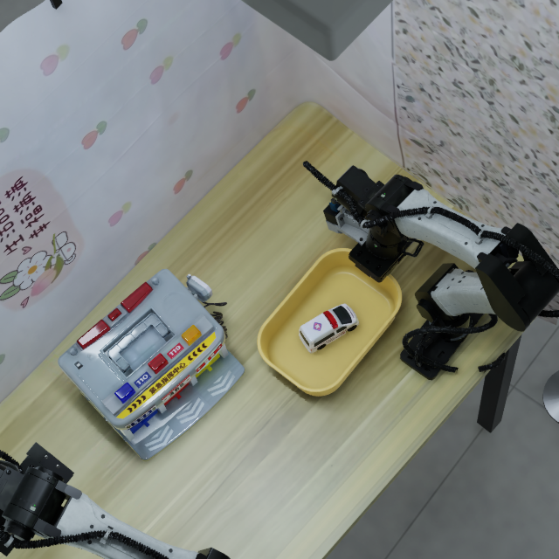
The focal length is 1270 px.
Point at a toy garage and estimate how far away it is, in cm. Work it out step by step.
Position in the image: (175, 359)
Edge pixels: (99, 413), (212, 317)
Size in pixels = √((212 - 99)² + (413 - 317)²) = 148 px
Real size ≈ 23.4 cm
Depth = focal length · real size / size in pixels = 1270 · 23.4 / 148 = 200.8 cm
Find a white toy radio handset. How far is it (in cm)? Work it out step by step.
Position in the image: (196, 287)
Edge pixels: (187, 278), (209, 297)
Size in pixels = √((209 - 187)² + (297 - 278)²) = 29 px
Real size ≈ 4.9 cm
Depth = focal length · real size / size in pixels = 1270 · 4.9 / 29 = 214.6 cm
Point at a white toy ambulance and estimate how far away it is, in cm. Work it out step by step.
Position in the image: (338, 319)
Edge pixels: (302, 342), (354, 311)
Size in pixels = √((354 - 302)² + (342 - 311)²) = 61 px
Real size ≈ 10.1 cm
Depth = focal length · real size / size in pixels = 1270 · 10.1 / 61 = 210.3 cm
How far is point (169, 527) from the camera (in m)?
2.042
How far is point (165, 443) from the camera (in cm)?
208.8
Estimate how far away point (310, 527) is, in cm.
202.2
